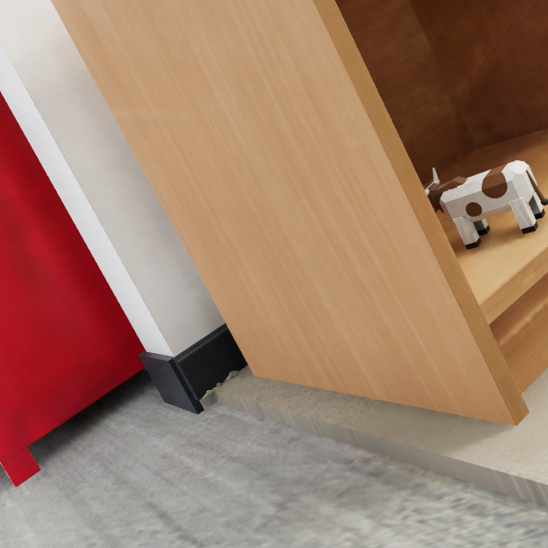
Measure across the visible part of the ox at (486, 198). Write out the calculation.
Physical span ≈ 6.5 cm
Opposite edges: (441, 211), (537, 184)
Span in pixels = sqrt((537 - 441)^2 + (211 - 184)^2) = 100 px
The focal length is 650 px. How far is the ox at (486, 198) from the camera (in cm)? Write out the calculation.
Depth = focal length * physical span / span in pixels = 650 * 6.5 / 100 = 42.2 cm
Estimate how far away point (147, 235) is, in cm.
64.8
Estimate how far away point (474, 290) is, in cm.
37.8
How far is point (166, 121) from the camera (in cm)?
51.5
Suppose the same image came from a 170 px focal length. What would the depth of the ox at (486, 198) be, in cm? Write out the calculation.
Depth = focal length * physical span / span in pixels = 170 * 6.5 / 100 = 11.1 cm
